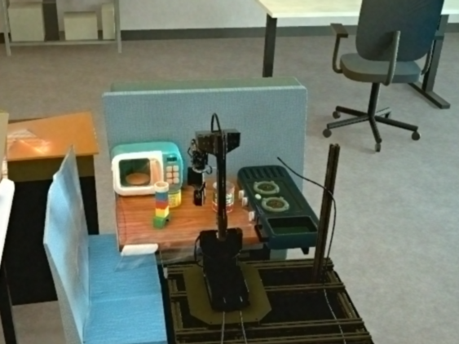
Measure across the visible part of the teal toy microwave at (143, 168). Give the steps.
True size ~ 22.9 cm
Edges: (111, 171), (182, 165)
Size in the image = sqrt((182 - 111)**2 + (171 - 165)**2) = 71 px
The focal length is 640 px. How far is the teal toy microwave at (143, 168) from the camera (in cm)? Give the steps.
Distance from the camera = focal length * true size / size in the image = 640 * 22.9 / 71 = 206.4 cm
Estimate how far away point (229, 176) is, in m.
2.24
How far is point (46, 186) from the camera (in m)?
2.46
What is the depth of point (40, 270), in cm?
265.2
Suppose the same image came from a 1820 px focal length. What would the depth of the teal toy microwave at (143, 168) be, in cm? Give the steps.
Distance from the camera = focal length * true size / size in the image = 1820 * 22.9 / 71 = 587.0 cm
